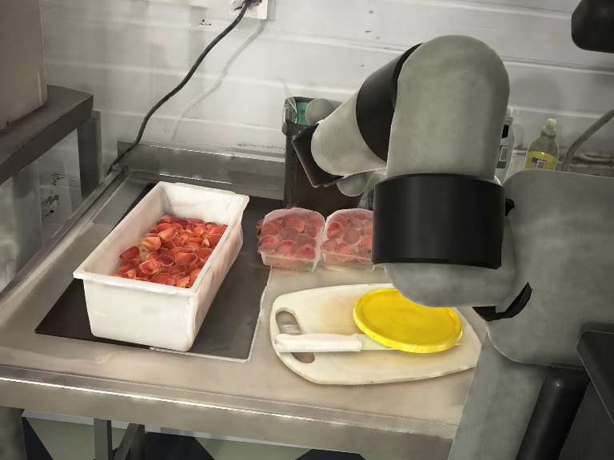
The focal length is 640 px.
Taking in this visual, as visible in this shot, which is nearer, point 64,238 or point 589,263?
point 589,263

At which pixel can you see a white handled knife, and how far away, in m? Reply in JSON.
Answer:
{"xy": [335, 341], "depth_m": 0.897}

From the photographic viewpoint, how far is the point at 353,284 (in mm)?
1083

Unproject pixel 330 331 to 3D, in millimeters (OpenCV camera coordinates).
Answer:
(35, 149, 947)

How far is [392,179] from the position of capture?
17.93 inches

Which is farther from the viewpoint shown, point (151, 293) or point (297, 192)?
point (297, 192)

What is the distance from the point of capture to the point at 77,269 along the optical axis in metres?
0.830

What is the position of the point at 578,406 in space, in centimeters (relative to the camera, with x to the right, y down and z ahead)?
(19.1, 12.5, 45.5)

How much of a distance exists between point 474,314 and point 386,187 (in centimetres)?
64.4

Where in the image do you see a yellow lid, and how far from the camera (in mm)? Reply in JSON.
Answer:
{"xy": [389, 315], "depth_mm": 983}

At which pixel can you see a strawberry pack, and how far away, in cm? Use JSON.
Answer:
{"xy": [289, 227], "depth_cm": 111.9}

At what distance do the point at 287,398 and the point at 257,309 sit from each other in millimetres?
191

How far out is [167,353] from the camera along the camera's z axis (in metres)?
0.876

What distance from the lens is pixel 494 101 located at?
0.450m

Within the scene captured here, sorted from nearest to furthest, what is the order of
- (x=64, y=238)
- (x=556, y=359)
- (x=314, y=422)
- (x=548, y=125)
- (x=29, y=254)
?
(x=556, y=359), (x=314, y=422), (x=64, y=238), (x=548, y=125), (x=29, y=254)

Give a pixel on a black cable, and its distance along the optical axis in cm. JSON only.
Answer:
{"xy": [245, 6], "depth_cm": 121.9}

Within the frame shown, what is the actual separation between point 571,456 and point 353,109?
30.9cm

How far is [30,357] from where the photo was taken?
2.755 feet

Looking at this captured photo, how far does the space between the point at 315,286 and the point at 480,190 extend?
25.40 inches

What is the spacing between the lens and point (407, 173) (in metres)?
0.458

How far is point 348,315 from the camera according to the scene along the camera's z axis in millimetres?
988
